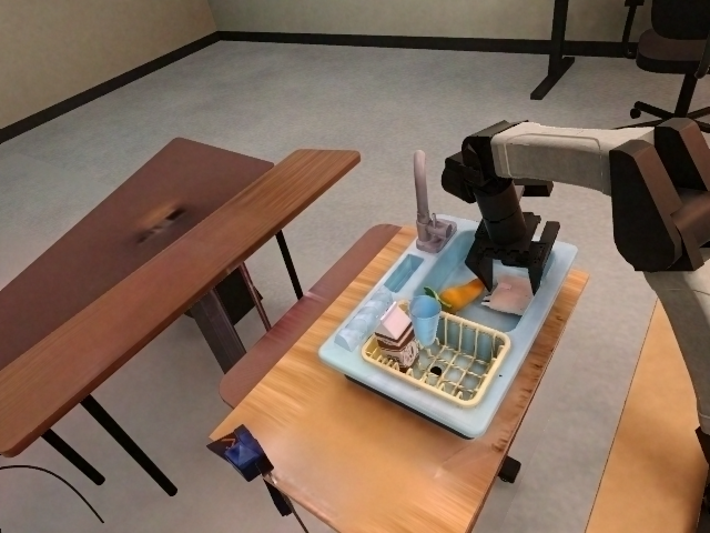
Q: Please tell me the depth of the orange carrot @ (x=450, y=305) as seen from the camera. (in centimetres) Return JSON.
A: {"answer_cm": 75.4}
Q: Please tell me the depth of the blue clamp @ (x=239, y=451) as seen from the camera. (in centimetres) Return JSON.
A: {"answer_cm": 62.8}
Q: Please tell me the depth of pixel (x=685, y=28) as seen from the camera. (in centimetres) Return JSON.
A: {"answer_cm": 187.1}
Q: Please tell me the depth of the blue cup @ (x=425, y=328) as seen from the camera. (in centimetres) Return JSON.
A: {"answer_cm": 69.1}
